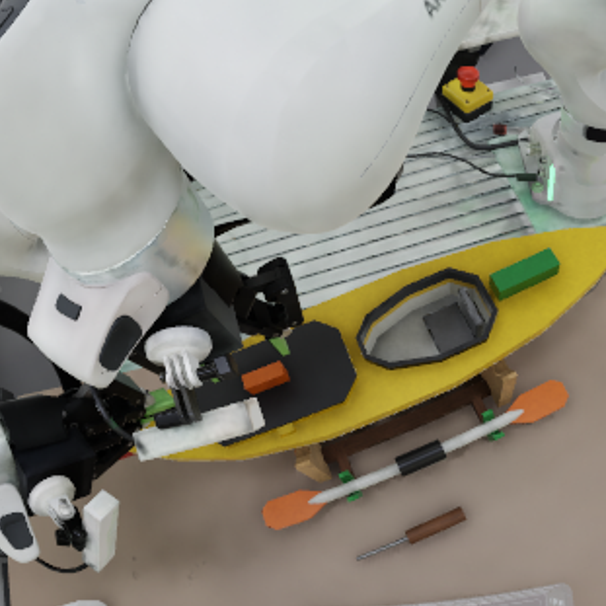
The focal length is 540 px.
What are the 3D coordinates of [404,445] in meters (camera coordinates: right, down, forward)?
(0.114, 0.166, 0.605)

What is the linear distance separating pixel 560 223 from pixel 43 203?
0.814 meters

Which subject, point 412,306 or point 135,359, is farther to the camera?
point 412,306

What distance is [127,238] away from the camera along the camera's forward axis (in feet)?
0.827

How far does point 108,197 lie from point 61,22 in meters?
0.080

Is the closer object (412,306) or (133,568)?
(412,306)

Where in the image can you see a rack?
[493, 380]

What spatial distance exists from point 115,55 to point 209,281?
0.151 m

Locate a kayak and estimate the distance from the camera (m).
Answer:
(406, 349), 0.560 m

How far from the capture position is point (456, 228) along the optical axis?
88.2cm

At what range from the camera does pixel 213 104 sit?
0.550ft

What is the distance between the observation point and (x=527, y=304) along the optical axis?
500mm

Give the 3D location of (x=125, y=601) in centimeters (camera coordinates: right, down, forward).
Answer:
(-23.1, 38.2, 59.7)

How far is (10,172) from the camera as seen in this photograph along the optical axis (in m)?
0.195

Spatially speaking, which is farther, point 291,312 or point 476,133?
point 476,133

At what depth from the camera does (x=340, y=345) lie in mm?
524

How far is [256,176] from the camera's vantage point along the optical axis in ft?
0.562

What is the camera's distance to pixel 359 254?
91.0 cm

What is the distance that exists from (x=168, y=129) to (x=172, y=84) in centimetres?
1.9
